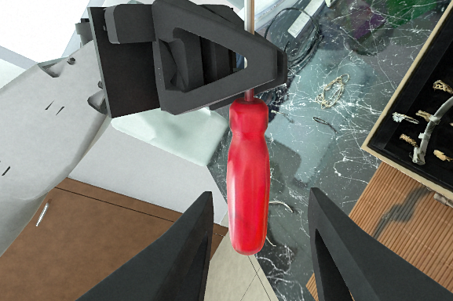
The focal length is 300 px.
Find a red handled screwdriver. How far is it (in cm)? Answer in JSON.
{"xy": [243, 110], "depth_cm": 15.4}
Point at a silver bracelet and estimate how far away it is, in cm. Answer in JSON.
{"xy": [424, 136], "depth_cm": 23.2}
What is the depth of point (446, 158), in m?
0.218
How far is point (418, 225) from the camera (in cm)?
24.1
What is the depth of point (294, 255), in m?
0.340
